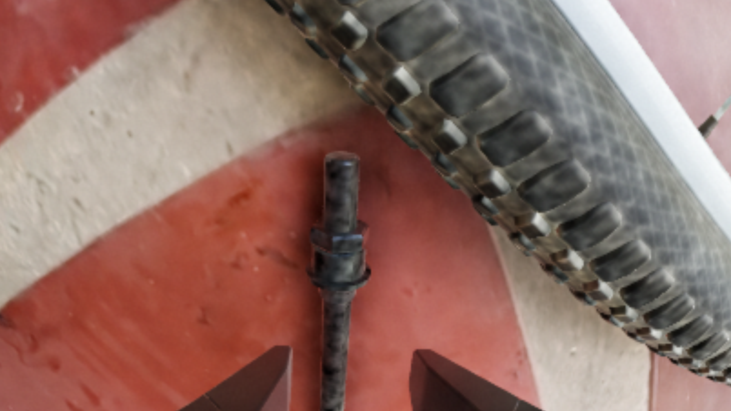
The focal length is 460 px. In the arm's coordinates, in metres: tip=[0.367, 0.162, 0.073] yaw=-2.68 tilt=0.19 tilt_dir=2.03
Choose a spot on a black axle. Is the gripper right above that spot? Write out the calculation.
Black axle: pixel (348, 235)
Going straight down, the gripper lands at: (346, 307)
Error right in the image ≈ -0.001 m
Error up in the image ≈ 0.024 m
Image right, in the arm's axes = (cos(yaw), sin(yaw)) = (cos(-2.68), sin(-2.68)) = (-0.895, -0.445)
Image up, in the arm's axes = (-sin(yaw), cos(yaw)) = (0.445, -0.895)
Move = error right × image right + error up × image up = -0.001 × (-0.895, -0.445) + 0.024 × (0.445, -0.895) = (0.012, -0.021) m
New position = tip + move = (0.367, 0.162) + (0.012, -0.021) = (0.379, 0.141) m
Distance to move = √(0.012² + (-0.021)²) = 0.024 m
Lined up (within 0.02 m)? 0.024 ≥ 0.02, so no
